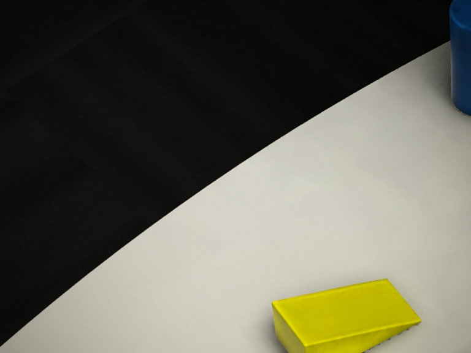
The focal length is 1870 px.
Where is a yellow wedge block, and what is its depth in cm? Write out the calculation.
Location: (358, 318)
Edge pixels: (275, 335), (411, 307)
Span in pixels = sqrt((411 - 275)**2 + (335 - 307)**2) = 139 px
Real span ~ 6.3 cm
Distance = focal length * real span / span in pixels = 1870 * 6.3 / 139 = 84.8 cm
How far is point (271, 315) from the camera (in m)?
0.859
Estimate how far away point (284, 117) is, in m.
1.896
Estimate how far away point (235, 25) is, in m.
1.992
